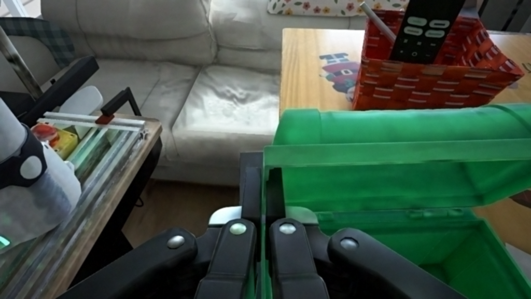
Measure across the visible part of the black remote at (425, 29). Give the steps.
Real span ≈ 3.9 cm
Opposite edges: (401, 21), (446, 37)
Apparent span = √((446 − 401)² + (37 − 21)²) = 48 px
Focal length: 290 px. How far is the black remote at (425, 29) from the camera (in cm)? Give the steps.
Depth = focal length × real span ÷ apparent span = 290 × 3.9 ÷ 48 = 23.6 cm
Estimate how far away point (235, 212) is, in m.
0.11
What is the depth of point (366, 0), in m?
1.35
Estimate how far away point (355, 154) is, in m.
0.12
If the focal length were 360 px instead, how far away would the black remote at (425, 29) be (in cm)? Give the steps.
Depth = focal length × real span ÷ apparent span = 360 × 3.9 ÷ 48 = 29.2 cm
